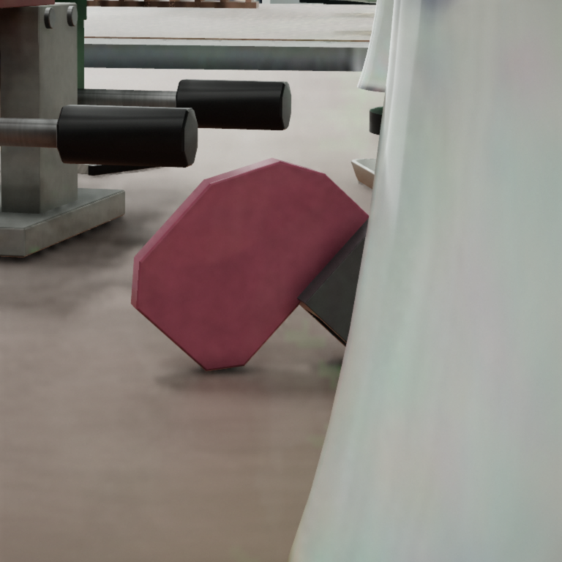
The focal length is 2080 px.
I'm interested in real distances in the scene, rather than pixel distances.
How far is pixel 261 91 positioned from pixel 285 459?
0.420 metres

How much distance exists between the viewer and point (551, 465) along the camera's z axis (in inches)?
9.05

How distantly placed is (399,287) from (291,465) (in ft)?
0.686

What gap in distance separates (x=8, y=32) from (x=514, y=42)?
570mm

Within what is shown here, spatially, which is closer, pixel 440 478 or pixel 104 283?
pixel 440 478

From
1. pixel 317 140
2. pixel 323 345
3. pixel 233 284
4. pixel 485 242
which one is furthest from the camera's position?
pixel 317 140

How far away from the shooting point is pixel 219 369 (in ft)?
1.857

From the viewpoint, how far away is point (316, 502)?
0.275m

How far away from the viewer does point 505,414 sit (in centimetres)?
23.6

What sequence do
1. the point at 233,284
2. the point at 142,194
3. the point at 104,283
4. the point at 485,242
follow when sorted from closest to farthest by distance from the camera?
the point at 485,242
the point at 233,284
the point at 104,283
the point at 142,194

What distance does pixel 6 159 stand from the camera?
0.796 m

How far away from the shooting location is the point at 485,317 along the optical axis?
24.0cm

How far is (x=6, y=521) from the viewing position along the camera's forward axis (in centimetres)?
41.4

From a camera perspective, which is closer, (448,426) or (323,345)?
(448,426)

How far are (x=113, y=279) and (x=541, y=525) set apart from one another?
1.629ft

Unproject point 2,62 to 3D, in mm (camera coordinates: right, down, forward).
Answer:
(-106, -83, 790)

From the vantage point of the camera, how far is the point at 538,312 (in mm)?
233

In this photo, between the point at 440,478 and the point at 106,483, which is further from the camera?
the point at 106,483

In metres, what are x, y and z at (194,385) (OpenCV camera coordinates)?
(-0.023, 0.027, 0.545)

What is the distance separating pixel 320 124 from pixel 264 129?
511 mm

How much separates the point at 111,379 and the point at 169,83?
4.136ft

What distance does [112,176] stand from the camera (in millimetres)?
1046

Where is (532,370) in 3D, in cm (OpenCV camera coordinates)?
(2.8, 1.0, 23.3)
